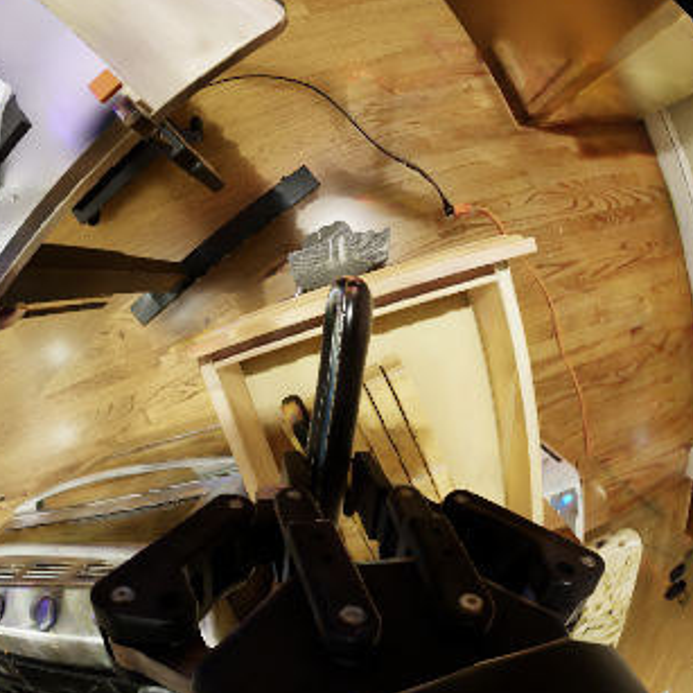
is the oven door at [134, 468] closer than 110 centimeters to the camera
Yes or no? Yes.
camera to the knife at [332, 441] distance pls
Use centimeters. Maybe 14.7 centimeters.
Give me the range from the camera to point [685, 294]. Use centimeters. Its depth is about 124.5 centimeters.
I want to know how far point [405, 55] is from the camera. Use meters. Its depth is about 1.085 meters.
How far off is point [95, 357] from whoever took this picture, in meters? Around 1.179 meters.
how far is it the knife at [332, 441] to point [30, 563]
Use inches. Just about 24.6 inches.
